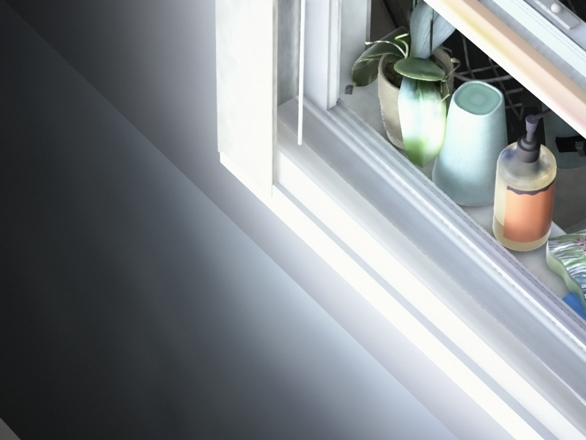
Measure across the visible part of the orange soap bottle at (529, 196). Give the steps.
True size: about 6.5 cm
Edge pixels: (494, 194), (553, 199)
Size in pixels = sqrt((553 - 494)^2 + (199 - 194)^2) = 59 px
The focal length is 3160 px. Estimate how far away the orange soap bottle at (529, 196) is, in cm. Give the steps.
Depth = focal length * true size / size in pixels = 3160 * 6.5 / 59 = 348.1 cm
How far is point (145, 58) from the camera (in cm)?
378.3
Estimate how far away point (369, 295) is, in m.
3.483
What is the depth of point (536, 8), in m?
3.119
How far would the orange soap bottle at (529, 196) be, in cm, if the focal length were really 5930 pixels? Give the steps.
Depth = focal length * true size / size in pixels = 5930 * 6.5 / 59 = 653.3 cm
